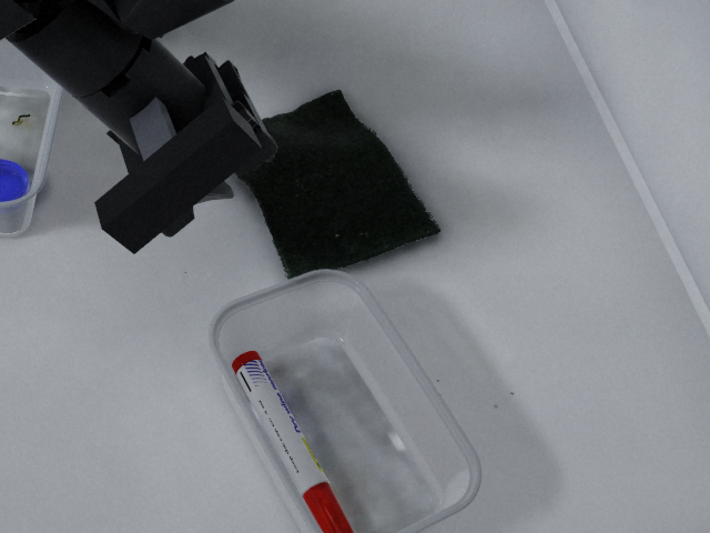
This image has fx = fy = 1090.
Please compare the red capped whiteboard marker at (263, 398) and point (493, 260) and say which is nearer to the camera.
red capped whiteboard marker at (263, 398)
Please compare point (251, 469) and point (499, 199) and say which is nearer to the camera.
point (251, 469)
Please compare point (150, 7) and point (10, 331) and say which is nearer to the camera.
point (150, 7)
